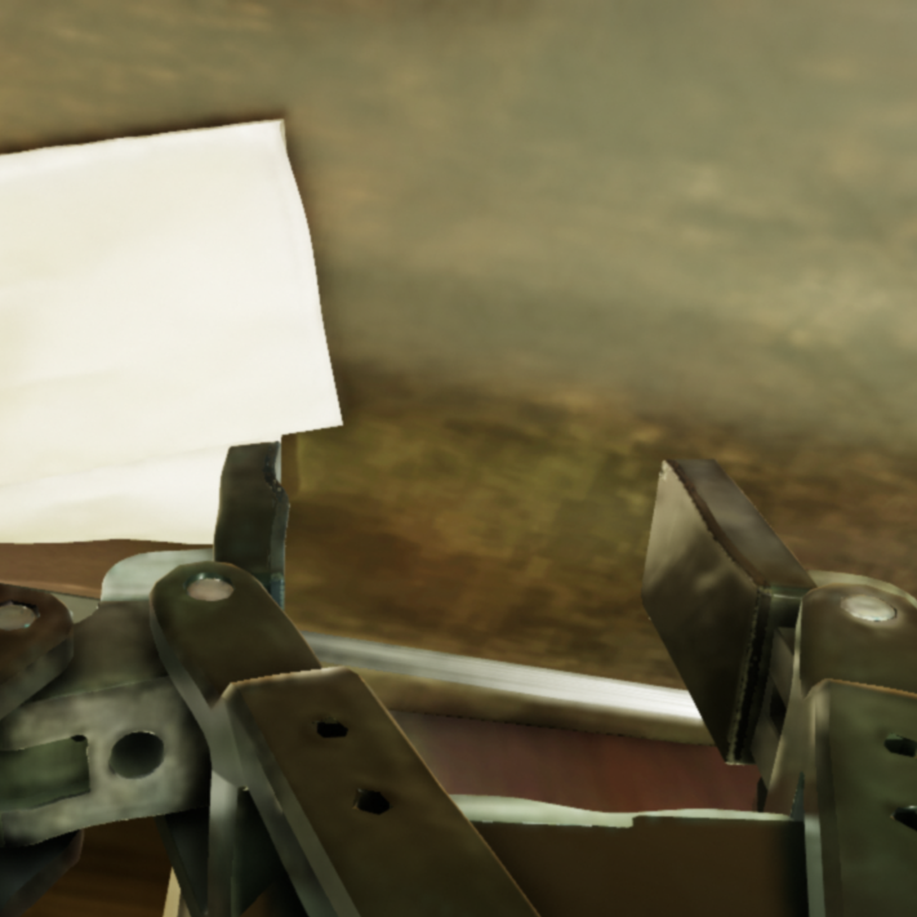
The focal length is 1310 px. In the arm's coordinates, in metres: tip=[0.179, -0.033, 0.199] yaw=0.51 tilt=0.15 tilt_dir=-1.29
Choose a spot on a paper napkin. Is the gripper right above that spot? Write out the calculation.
Paper napkin: pixel (1, 332)
Where the gripper would land: (403, 121)
Error right in the image ≈ -0.101 m
Error up in the image ≈ -0.060 m
Image right, in the arm's axes = (cos(yaw), sin(yaw)) = (cos(0.51), sin(0.51)) = (0.873, 0.488)
Image up, in the arm's axes = (-sin(yaw), cos(yaw)) = (-0.488, 0.873)
Move = error right × image right + error up × image up = -0.101 × (0.873, 0.488) + (-0.060) × (-0.488, 0.873) = (-0.059, -0.102) m
Goal = tip + move = (0.179, -0.033) + (-0.059, -0.102) = (0.120, -0.135) m
Distance to move = √((-0.059)² + (-0.102)²) = 0.118 m
Lined up (within 0.02 m)? 0.118 ≥ 0.02, so no
